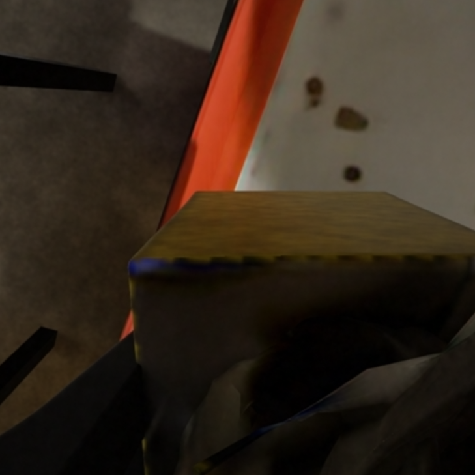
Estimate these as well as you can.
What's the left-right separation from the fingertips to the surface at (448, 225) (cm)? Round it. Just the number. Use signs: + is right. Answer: +2
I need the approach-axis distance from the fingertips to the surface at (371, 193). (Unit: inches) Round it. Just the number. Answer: 2
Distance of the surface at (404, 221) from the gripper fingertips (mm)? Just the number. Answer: 23
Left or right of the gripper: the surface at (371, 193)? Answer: right
